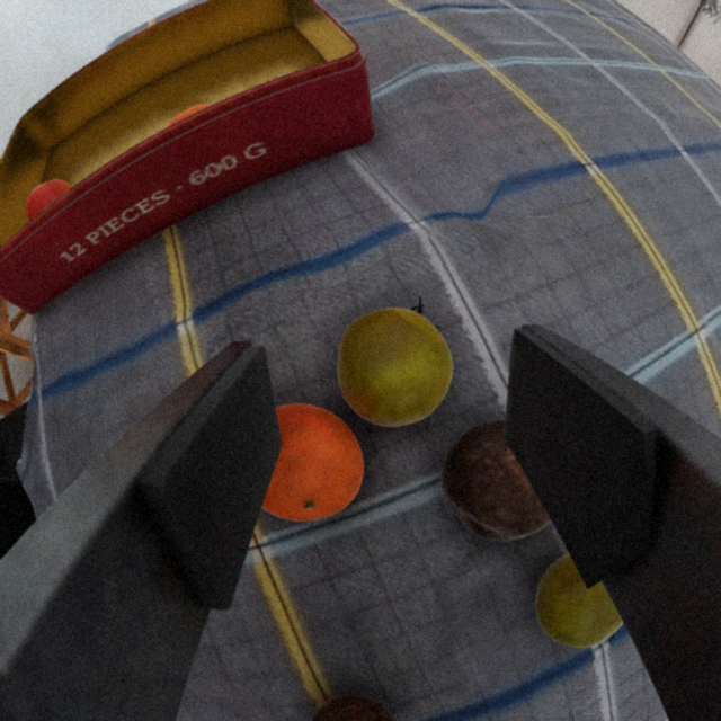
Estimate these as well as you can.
Measured from the camera, the green tomato at pixel (412,368) is 98 millimetres away.
Depth comparison of the surface at (452,594) and the surface at (276,72): the farther is the surface at (276,72).
The surface at (446,384) lies at roughly 105 millimetres from the camera.
The camera is separated from the surface at (418,718) by 98 millimetres.
The estimated depth of the surface at (6,545) from the camera is 231 millimetres.
Looking through the camera, the surface at (49,327) is about 158 millimetres away.
The estimated depth of the surface at (58,428) from the camera is 141 millimetres.
